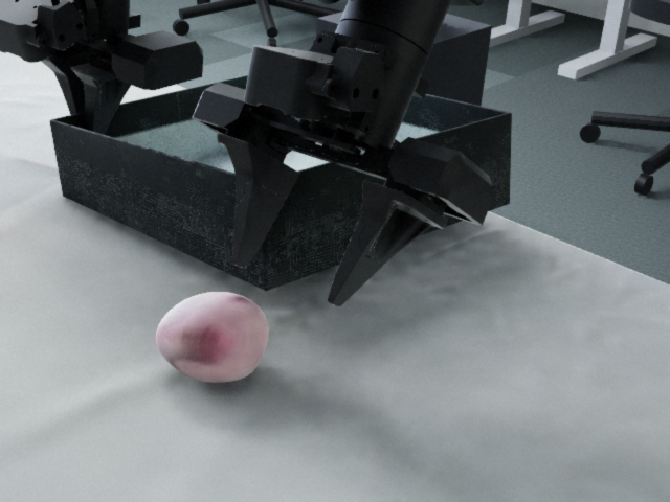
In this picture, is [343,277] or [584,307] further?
[584,307]

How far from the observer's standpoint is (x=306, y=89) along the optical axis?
55.4 centimetres

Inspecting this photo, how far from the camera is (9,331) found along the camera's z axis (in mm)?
682

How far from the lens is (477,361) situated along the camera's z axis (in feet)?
2.26

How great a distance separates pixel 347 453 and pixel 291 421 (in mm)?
41

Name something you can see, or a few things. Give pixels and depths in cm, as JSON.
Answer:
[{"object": "pink egg", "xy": [217, 333], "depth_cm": 61.2}]

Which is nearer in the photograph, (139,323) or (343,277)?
(343,277)

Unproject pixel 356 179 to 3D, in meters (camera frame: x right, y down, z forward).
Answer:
(0.015, -0.049, 0.726)

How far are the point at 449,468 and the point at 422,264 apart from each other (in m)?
0.24

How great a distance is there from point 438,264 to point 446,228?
0.207 feet

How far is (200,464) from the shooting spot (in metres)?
0.58

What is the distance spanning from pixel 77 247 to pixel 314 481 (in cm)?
30.9

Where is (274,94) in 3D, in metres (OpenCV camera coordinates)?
(-0.032, -0.083, 0.563)

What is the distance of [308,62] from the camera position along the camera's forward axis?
0.55 meters

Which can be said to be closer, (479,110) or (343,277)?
(343,277)

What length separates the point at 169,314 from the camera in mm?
632

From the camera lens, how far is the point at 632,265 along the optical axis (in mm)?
2435

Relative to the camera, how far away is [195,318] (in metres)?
0.61
